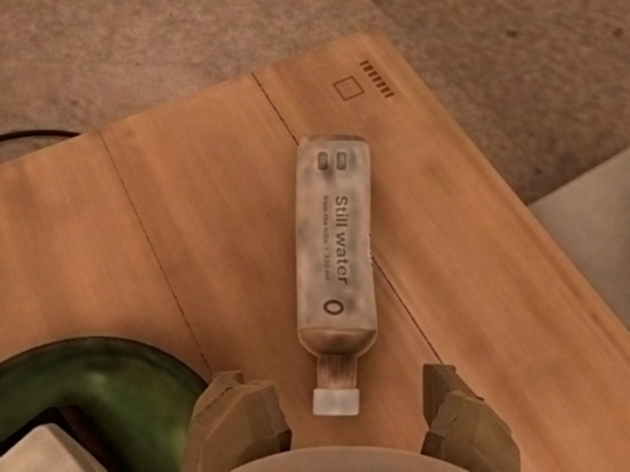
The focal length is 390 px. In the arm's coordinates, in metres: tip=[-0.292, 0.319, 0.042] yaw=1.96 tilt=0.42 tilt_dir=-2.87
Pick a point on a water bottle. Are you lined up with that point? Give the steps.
Water bottle: at (339, 240)
Where the gripper would land: (320, 391)
Gap right in the image ≈ 0.012 m
Gap up in the image ≈ 0.099 m
Image right, in the arm's axes = (cos(yaw), sin(yaw)) = (cos(1.96), sin(1.96)) = (-0.379, 0.925)
Image up, in the arm's axes = (-sin(yaw), cos(yaw)) = (-0.925, -0.379)
Move = gap right * image right + gap up * image up = 0.012 * (-0.379, 0.925) + 0.099 * (-0.925, -0.379) = (-0.096, -0.026) m
Target = tip + move = (-0.292, 0.319) + (-0.096, -0.026) = (-0.388, 0.293) m
Distance to move = sqrt((-0.096)^2 + (-0.026)^2) = 0.099 m
Lined up (within 0.02 m)? 0.099 >= 0.02, so no
